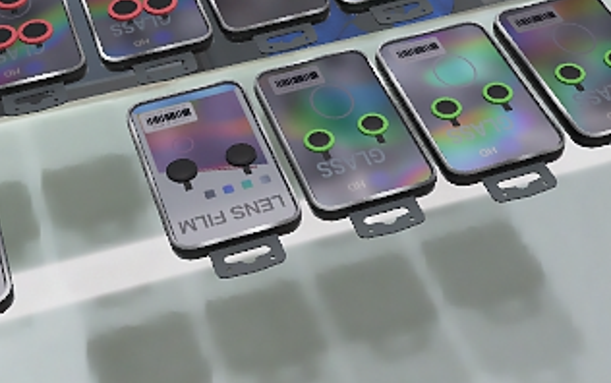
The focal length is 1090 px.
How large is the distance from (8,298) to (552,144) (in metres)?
0.232

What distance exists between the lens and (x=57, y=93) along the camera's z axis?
1.642 feet

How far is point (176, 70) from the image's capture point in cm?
50.9

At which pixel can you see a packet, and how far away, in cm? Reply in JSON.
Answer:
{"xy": [335, 138], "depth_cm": 47.0}

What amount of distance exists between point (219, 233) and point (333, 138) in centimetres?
6.9

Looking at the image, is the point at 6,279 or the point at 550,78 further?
the point at 550,78

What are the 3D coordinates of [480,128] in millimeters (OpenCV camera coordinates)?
(75, -27, 472)

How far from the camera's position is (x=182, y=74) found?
1.665ft

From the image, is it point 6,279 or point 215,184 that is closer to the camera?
point 6,279

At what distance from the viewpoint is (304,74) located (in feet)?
1.638

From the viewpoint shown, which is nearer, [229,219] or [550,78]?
[229,219]

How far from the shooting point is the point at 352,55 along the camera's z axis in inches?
19.99

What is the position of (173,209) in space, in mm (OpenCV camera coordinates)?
(-54, 7, 444)

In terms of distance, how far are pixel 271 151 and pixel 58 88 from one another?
0.111 m

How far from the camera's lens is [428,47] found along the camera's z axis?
51.0 cm

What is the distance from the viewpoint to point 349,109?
0.483 metres

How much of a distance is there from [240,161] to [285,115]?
0.114 feet

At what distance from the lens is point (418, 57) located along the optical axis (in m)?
0.506
